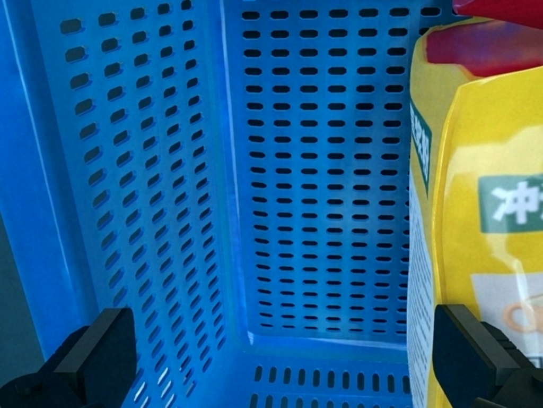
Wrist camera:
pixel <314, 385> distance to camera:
29.6 cm.
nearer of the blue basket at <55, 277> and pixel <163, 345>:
The blue basket at <55, 277>.
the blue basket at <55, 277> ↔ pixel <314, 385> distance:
19.0 cm.
